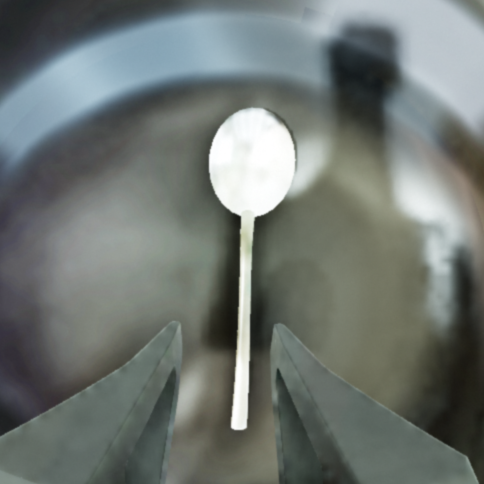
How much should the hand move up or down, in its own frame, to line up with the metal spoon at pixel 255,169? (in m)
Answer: Up: 0.041m
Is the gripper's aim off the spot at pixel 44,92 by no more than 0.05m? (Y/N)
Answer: N
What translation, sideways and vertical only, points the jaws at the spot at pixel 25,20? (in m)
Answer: Left: 0.073m, up: 0.108m
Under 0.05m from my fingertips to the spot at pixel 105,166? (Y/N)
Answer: N
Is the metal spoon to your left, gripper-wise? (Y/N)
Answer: N
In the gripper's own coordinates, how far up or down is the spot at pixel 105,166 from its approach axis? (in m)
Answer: Up: 0.044m
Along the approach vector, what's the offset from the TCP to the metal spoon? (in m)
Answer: About 0.061m
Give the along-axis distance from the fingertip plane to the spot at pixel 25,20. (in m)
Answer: About 0.026m
